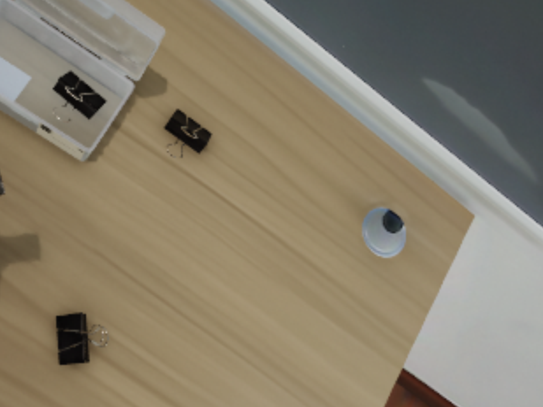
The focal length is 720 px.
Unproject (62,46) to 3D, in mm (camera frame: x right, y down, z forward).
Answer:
(-225, -168, 783)

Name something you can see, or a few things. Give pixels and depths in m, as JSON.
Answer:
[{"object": "black binder clip", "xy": [69, 330], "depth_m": 0.713}, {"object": "clear plastic box", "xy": [30, 55], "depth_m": 0.785}]

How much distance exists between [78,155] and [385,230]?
38.8 centimetres

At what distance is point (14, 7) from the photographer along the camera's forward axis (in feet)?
2.493

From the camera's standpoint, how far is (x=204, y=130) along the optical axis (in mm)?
844

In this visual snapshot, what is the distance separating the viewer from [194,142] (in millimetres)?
829

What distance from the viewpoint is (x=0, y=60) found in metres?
0.770

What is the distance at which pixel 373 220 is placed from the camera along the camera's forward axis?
2.986 feet

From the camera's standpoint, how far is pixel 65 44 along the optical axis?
0.777 m

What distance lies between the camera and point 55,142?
76.3 cm

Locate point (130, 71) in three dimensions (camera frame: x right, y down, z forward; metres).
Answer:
(-0.151, -0.141, 0.781)

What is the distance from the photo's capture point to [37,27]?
0.772 metres
